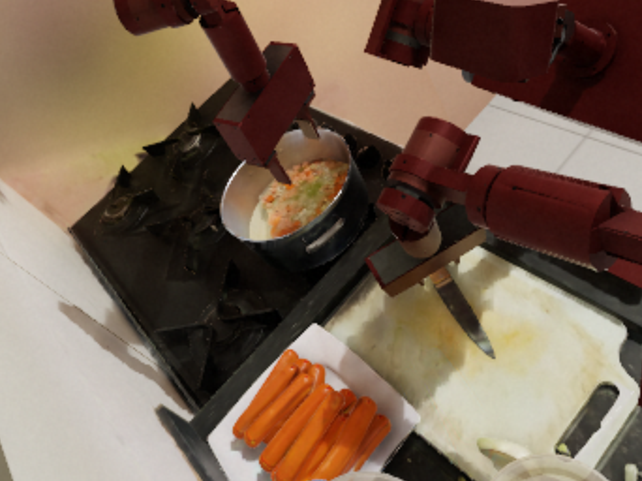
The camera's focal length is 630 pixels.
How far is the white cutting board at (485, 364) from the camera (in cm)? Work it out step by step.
Real size ≈ 24.9 cm
Endpoints: (424, 439), (551, 285)
Size in the image = sqrt((551 - 424)^2 + (439 - 285)^2) = 200 px
Depth = focal length * real size / size in the image = 630 * 24.9 / 200 = 78.4 cm
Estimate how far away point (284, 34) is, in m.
1.864
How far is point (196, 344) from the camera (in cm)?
114.3
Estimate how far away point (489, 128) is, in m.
2.480
